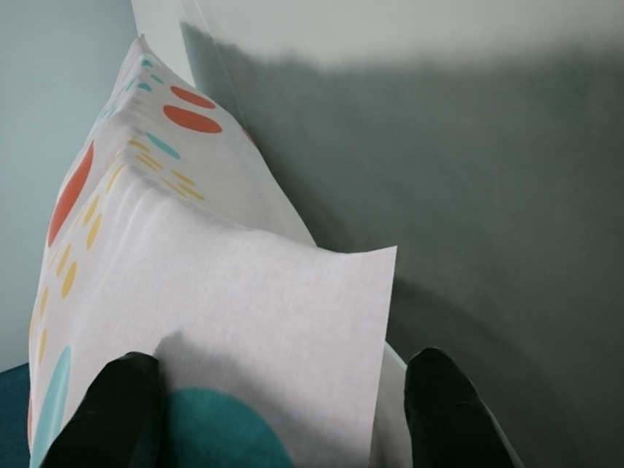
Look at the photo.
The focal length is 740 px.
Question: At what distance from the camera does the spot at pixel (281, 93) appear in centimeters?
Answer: 47.8 centimetres

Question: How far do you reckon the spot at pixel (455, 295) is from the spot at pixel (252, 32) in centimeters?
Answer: 25.8 centimetres

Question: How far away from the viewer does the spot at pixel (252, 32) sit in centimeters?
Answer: 50.0 centimetres

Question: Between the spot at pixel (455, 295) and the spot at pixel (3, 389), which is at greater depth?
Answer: The spot at pixel (3, 389)

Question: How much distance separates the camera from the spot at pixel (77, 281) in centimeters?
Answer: 22.5 centimetres

